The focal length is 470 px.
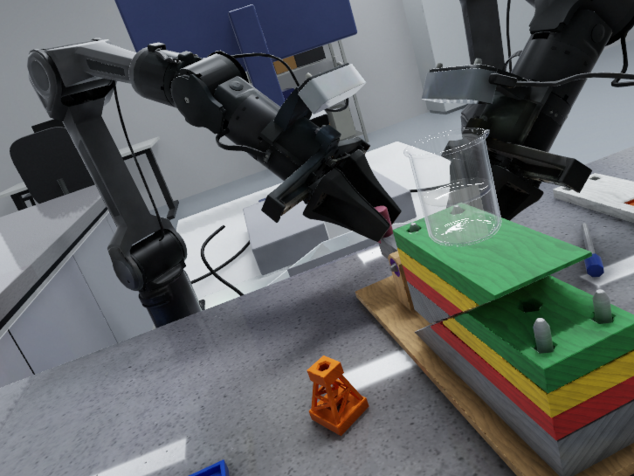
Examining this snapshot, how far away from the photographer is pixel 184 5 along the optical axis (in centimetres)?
99.2

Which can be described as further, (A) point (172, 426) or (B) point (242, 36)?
(B) point (242, 36)

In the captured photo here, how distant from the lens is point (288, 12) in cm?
104.1

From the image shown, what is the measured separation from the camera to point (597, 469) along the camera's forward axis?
9.36 inches

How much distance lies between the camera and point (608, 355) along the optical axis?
22.3 cm

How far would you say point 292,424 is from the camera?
341 millimetres

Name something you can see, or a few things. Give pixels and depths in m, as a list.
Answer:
- yellow slab (553, 404): 0.222 m
- derrick (328, 373): 0.313 m
- green slab (482, 276): 0.244 m
- clear beaker (472, 195): 0.261 m
- red slab (613, 395): 0.231 m

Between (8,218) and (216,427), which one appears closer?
(216,427)

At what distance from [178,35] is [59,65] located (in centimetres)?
52.5

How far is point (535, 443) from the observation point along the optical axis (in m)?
0.251

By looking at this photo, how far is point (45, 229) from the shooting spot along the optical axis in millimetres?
1369

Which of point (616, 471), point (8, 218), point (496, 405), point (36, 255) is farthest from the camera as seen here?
point (8, 218)

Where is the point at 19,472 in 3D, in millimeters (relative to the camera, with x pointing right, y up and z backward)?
(-239, -187, -384)

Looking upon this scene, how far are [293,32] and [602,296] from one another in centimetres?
99.1

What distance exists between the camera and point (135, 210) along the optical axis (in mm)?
678

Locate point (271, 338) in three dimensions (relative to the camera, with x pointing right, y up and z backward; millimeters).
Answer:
(-44, -95, -453)

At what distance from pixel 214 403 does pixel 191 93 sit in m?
0.281

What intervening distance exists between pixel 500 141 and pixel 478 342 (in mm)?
181
